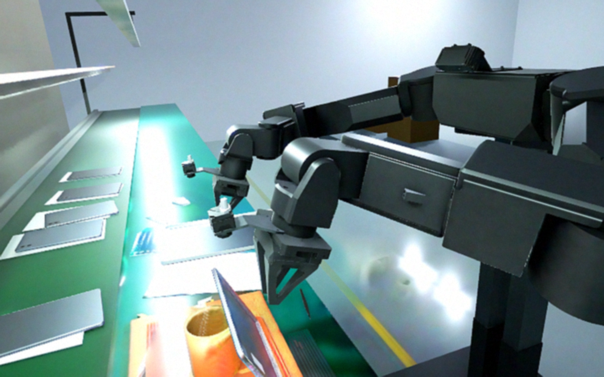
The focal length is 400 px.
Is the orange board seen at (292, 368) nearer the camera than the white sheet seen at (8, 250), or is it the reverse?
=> the orange board
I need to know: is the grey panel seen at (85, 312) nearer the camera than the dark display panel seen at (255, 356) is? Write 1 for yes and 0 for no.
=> 0
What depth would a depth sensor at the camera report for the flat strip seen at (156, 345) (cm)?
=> 78.2 cm
